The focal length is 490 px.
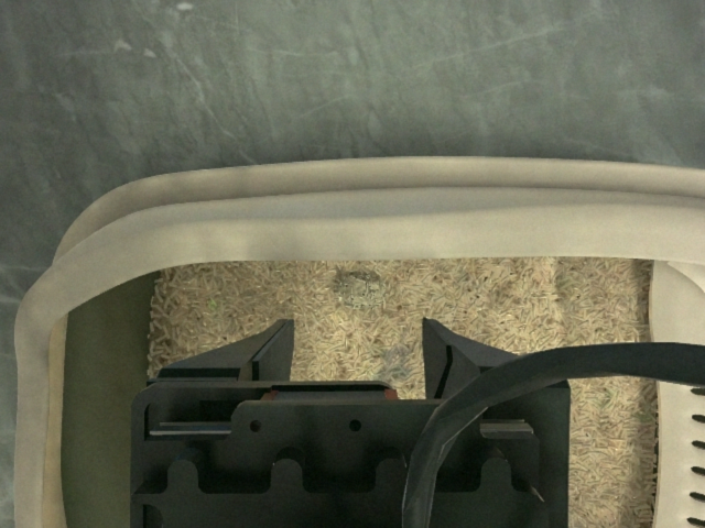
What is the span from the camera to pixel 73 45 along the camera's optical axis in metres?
0.267

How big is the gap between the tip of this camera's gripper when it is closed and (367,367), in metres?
0.089

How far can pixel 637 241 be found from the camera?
0.186 m

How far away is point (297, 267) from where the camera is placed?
0.896ft

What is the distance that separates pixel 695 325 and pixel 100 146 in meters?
0.311

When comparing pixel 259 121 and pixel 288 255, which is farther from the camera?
pixel 259 121

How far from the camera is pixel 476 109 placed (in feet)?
0.888

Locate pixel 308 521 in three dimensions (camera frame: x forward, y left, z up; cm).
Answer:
(9.3, 0.8, -4.9)

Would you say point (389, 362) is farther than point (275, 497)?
Yes

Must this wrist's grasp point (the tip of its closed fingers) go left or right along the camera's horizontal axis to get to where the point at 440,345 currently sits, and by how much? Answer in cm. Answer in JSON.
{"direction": "right", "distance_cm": 2.7}

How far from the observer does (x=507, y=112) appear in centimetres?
27.1

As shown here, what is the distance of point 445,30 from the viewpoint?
266mm

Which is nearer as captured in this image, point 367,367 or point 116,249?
point 116,249

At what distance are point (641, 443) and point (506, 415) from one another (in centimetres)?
22.5

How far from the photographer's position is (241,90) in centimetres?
26.9

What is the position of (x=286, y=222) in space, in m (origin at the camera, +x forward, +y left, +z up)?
(0.165, 0.022, 0.014)

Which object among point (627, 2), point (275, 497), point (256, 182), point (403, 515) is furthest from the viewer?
point (627, 2)

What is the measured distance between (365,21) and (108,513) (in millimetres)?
292

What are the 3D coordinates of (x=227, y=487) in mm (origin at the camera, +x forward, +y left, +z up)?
(95, 24, -44)

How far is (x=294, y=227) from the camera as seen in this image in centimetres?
16.4

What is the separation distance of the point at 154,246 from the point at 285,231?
1.80 inches

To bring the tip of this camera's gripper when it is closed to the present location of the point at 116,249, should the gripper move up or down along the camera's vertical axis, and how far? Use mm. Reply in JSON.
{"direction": "up", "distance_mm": 42}

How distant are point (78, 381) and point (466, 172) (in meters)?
0.202

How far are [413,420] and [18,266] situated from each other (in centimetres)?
27.4

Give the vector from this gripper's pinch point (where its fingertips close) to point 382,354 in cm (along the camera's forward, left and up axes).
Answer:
(8.5, -1.6, -1.5)

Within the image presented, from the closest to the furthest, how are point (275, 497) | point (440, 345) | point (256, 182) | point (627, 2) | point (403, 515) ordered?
point (403, 515)
point (275, 497)
point (440, 345)
point (256, 182)
point (627, 2)

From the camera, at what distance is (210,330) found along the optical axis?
27.2 centimetres
